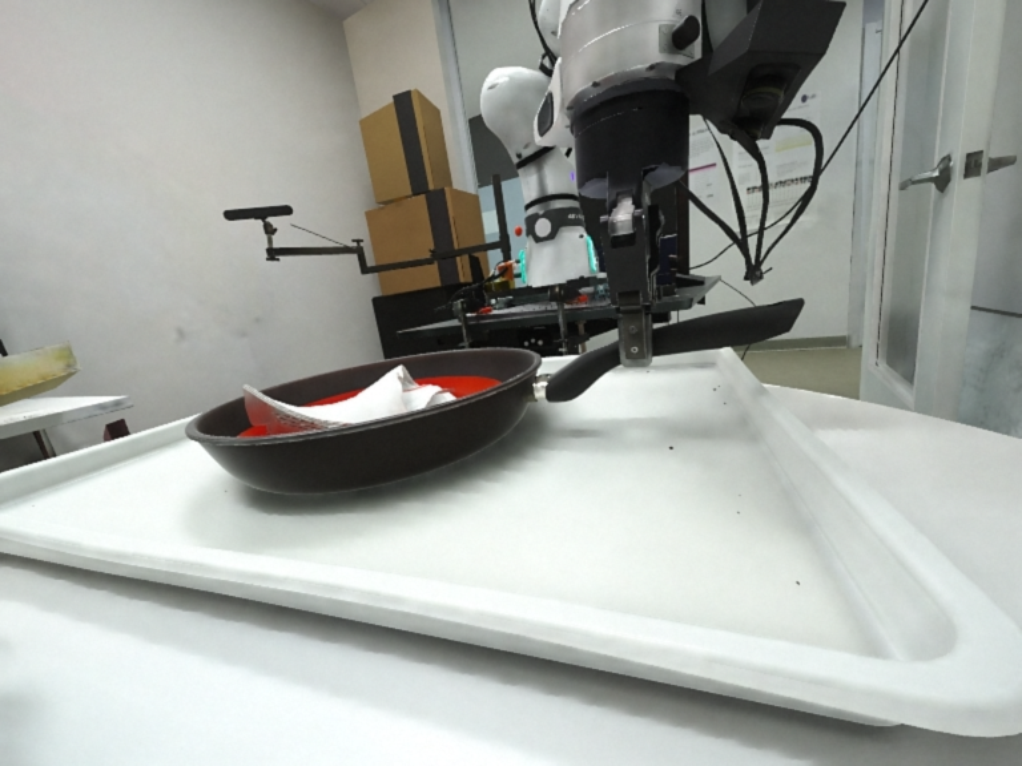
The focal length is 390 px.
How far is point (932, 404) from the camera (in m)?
1.116
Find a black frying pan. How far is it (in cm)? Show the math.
Pixel: (401, 446)
Endpoints: (211, 456), (598, 379)
Span in the image = sqrt((598 - 211)^2 + (456 - 379)^2) = 395 px
Real span: about 27.6 cm
Distance from the camera = focal length * real span / span in the image = 390 * 27.6 / 395 = 27.3 cm
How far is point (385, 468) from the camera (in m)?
0.262
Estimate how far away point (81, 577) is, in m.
0.231
